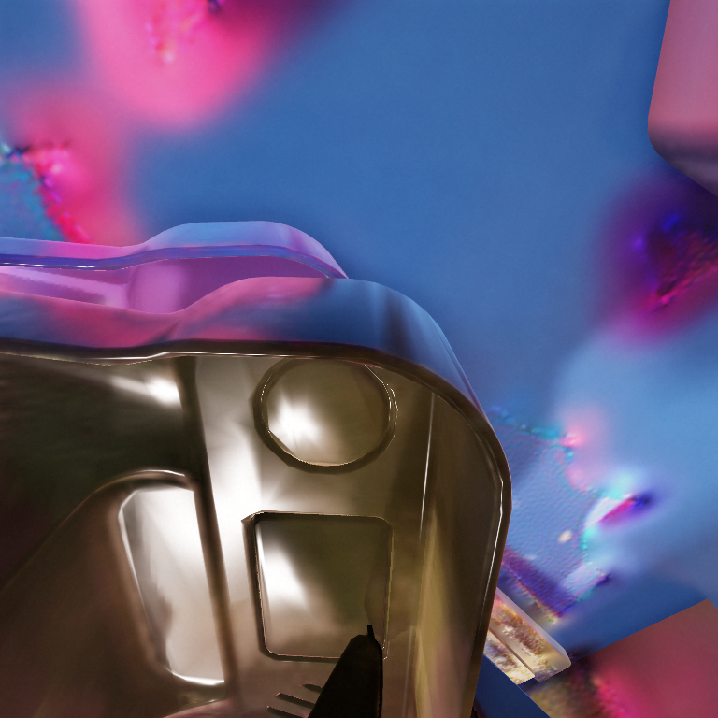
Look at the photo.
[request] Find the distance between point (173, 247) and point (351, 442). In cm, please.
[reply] roughly 3.3 cm
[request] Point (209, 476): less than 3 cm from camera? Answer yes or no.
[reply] No.
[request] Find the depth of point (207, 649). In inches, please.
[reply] Roughly 3.2 in.
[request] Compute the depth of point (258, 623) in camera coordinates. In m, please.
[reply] Its depth is about 0.080 m.
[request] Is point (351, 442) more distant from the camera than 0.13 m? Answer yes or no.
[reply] No.
